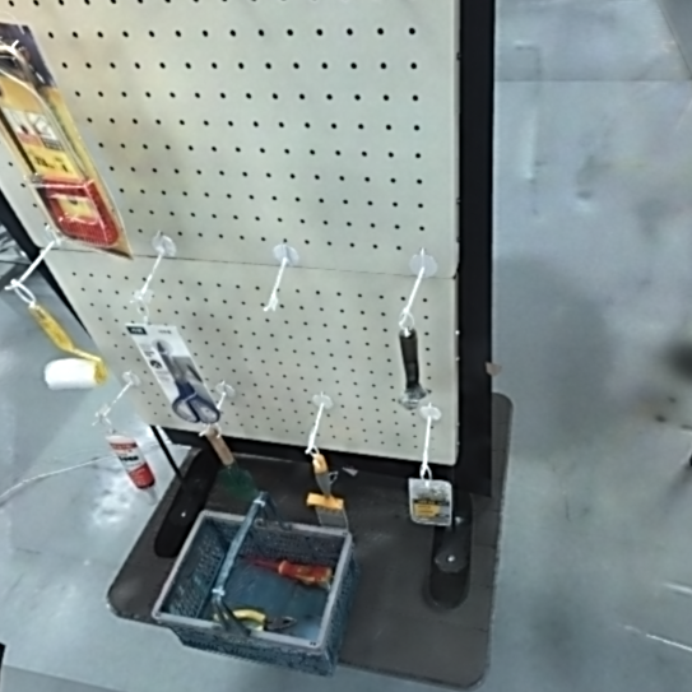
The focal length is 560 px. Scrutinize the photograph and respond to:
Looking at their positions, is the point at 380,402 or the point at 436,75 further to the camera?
the point at 380,402

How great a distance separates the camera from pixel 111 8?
1.872ft

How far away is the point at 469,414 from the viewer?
967 millimetres

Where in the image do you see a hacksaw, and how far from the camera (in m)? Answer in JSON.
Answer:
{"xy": [54, 185], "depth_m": 0.633}

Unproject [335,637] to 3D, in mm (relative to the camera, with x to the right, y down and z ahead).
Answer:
(-15, 524, 1006)

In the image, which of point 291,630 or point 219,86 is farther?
point 291,630

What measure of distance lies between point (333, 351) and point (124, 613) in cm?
72.0

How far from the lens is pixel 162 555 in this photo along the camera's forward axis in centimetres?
120.5

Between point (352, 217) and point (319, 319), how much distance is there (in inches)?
7.14

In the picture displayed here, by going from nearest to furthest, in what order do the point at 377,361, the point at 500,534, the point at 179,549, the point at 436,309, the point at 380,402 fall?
1. the point at 436,309
2. the point at 377,361
3. the point at 380,402
4. the point at 500,534
5. the point at 179,549

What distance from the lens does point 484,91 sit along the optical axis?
54.4 centimetres

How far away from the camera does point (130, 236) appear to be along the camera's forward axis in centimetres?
78.1

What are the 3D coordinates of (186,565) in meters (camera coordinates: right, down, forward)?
(-0.283, 0.396, 1.041)

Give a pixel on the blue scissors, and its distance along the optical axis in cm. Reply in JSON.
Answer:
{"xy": [176, 361], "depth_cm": 80.0}

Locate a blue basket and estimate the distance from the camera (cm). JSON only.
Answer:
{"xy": [279, 590], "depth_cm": 110.6}

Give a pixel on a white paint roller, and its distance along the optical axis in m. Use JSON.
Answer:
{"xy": [66, 375], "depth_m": 0.876}

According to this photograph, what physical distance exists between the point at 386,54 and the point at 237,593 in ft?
3.255

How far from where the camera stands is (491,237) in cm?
66.1

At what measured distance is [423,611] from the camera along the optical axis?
1.033 m

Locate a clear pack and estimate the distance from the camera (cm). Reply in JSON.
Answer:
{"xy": [431, 493], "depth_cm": 85.7}

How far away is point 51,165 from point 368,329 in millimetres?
409

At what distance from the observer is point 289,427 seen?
99.5 cm
